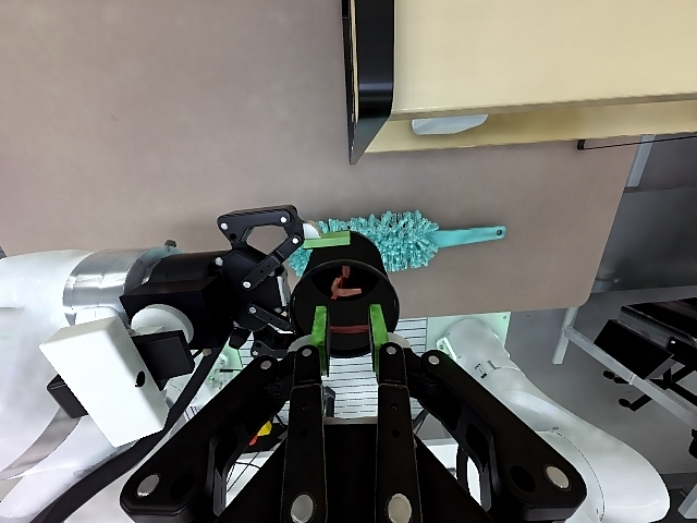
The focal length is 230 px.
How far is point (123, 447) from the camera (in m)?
0.235
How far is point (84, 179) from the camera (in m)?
0.415
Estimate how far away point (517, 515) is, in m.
0.065
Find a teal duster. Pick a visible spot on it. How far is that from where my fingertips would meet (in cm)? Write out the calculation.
Where the fingertips would meet: at (349, 318), depth ≈ 15.8 cm
Teal duster: at (410, 240), depth ≈ 38.7 cm
Forward = object depth - fingertip depth = 38.7 - 15.8 = 22.9 cm
Right of the fingertips ≈ 10.2 cm
Down from the fingertips ≈ -7.4 cm
Straight-line distance = √(forward² + right² + down²) = √(22.9² + 10.2² + (-7.4)²) = 26.1 cm
